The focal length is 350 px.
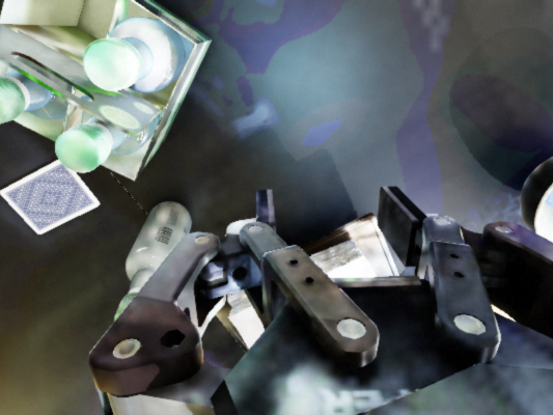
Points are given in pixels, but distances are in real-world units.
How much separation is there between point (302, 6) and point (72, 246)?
0.366m

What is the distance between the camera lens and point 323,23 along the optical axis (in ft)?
1.078

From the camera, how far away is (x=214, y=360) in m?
0.520

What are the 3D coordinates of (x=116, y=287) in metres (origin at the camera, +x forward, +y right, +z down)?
(0.446, -0.206, 0.104)

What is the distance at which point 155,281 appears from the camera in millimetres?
98

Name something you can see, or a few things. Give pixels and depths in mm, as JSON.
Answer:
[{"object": "playing cards", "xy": [50, 205], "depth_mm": 386}]

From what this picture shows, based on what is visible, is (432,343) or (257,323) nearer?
(432,343)

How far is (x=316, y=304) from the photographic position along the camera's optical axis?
8.2 cm

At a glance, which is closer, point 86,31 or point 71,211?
point 86,31

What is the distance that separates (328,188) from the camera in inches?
15.99

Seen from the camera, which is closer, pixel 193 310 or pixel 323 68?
pixel 193 310

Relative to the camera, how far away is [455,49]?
1.145ft

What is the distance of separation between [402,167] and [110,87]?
12.50 inches

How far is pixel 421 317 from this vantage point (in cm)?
8.7

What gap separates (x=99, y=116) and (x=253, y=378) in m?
0.173

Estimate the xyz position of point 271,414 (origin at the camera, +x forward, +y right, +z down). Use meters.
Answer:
(0.065, -0.001, 0.038)

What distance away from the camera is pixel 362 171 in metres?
0.400

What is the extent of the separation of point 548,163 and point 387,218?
315mm
